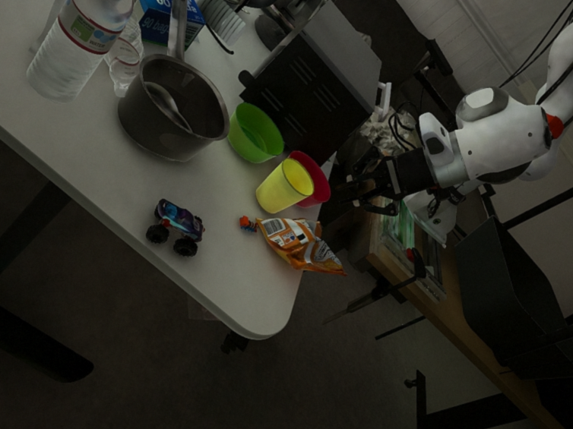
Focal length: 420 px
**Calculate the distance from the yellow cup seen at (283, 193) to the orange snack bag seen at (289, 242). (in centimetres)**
~8.3 cm

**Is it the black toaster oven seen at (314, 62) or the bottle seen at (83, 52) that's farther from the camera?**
The black toaster oven

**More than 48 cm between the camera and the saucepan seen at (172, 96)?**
Yes

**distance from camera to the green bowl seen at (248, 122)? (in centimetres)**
~84.5 cm

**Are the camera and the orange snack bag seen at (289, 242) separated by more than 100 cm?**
No

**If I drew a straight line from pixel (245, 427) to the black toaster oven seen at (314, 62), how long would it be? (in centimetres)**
~116.6 cm

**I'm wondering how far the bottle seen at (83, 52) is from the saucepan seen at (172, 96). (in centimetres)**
~21.2 cm

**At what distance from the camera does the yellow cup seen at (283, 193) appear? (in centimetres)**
~70.8 cm

